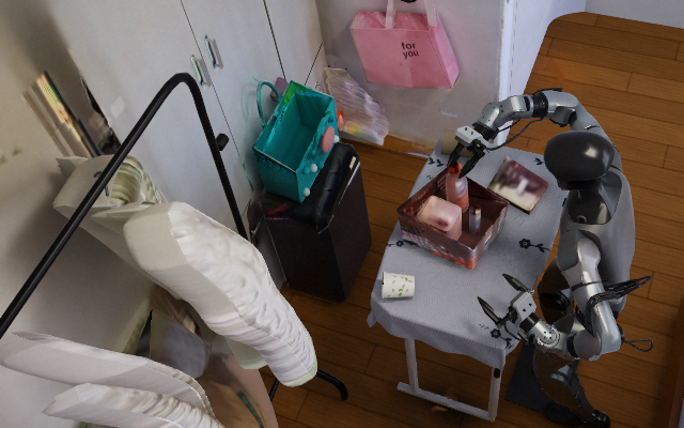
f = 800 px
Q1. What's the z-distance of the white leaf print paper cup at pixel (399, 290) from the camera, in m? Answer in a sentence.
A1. In this image, the depth of the white leaf print paper cup at pixel (399, 290) is roughly 2.05 m.

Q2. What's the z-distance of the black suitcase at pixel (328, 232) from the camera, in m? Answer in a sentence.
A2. In this image, the depth of the black suitcase at pixel (328, 232) is roughly 2.54 m.

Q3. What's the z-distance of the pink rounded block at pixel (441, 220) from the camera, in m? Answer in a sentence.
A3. In this image, the depth of the pink rounded block at pixel (441, 220) is roughly 2.05 m.

